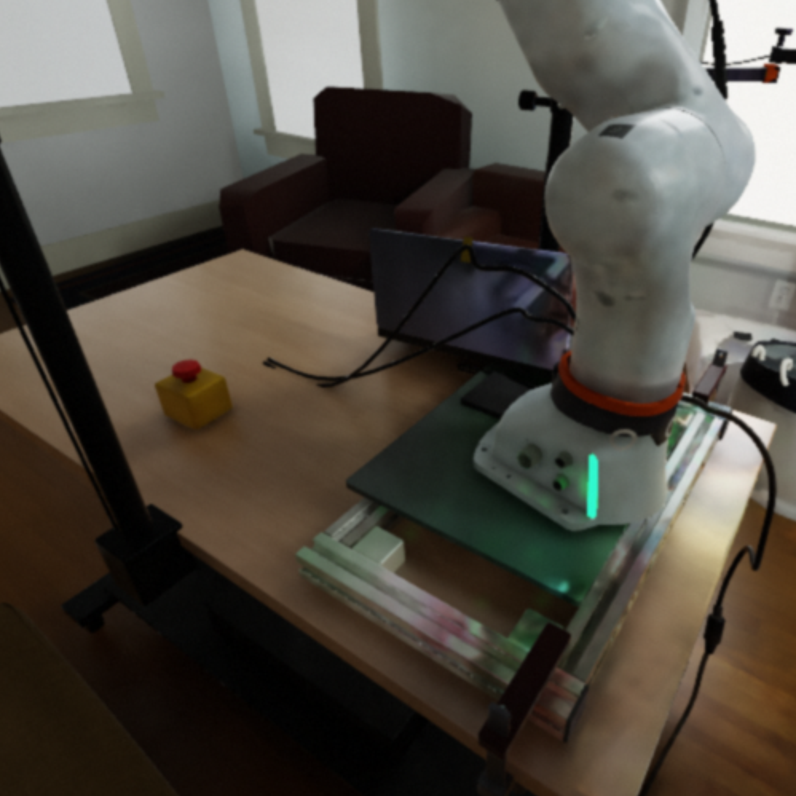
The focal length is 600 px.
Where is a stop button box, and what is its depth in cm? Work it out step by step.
Location: (198, 386)
Endpoints: (162, 408), (224, 377)
Apparent span = √((224 - 162)² + (408 - 377)²) = 69 px
Real span ≈ 9.7 cm
Distance from the camera = focal length · real span / apparent span = 600 · 9.7 / 69 = 84.3 cm
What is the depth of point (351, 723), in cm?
104.0
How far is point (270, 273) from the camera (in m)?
1.293
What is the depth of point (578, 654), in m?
0.543
